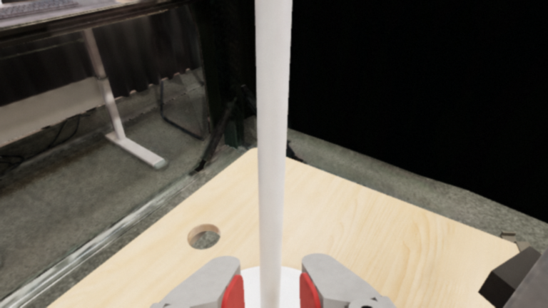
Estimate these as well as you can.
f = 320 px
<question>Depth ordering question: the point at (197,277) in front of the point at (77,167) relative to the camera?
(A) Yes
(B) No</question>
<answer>(A)</answer>
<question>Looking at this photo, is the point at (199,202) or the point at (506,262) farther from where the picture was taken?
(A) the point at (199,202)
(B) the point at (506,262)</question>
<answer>(A)</answer>
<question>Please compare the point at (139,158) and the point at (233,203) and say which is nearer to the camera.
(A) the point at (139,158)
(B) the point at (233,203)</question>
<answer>(B)</answer>
